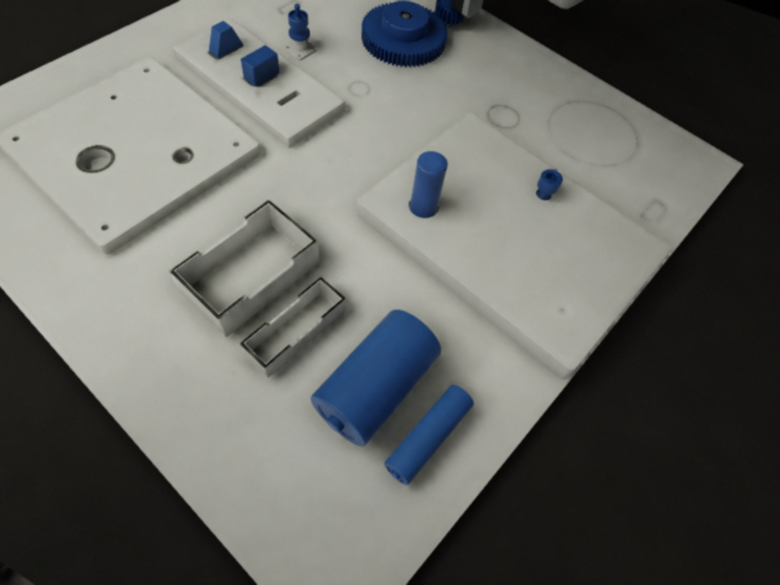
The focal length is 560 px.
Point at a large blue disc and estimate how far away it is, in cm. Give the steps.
Pixel: (392, 34)
Opposite edges: (361, 34), (446, 34)
Apparent size = 446 - 361 = 85 px
True size ≈ 6.2 cm
Distance = focal length * true size / apparent size = 560 * 6.2 / 85 = 40.8 cm
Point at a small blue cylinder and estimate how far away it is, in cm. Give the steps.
Pixel: (402, 461)
Opposite edges: (393, 477), (464, 390)
Apparent size = sqrt((464 - 393)^2 + (477 - 390)^2) = 112 px
True size ≈ 5.2 cm
Distance = focal length * true size / apparent size = 560 * 5.2 / 112 = 26.0 cm
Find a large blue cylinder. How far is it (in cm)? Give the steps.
Pixel: (369, 366)
Opposite edges: (331, 428), (426, 326)
Apparent size = sqrt((426 - 331)^2 + (428 - 326)^2) = 139 px
True size ≈ 6.3 cm
Distance = focal length * true size / apparent size = 560 * 6.3 / 139 = 25.4 cm
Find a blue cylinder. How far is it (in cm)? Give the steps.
Pixel: (428, 187)
Opposite edges: (413, 181), (442, 187)
Apparent size = sqrt((442 - 413)^2 + (187 - 181)^2) = 30 px
True size ≈ 1.6 cm
Distance = focal length * true size / apparent size = 560 * 1.6 / 30 = 29.9 cm
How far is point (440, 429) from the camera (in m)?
0.254
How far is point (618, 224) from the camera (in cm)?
32.3
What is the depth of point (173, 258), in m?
0.305
